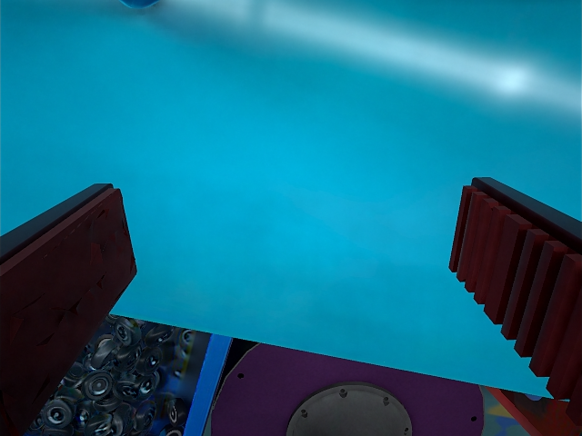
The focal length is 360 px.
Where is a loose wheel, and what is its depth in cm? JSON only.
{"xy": [125, 325], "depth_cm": 38.7}
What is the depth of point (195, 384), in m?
0.471
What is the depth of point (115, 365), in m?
0.395
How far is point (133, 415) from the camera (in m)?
0.462
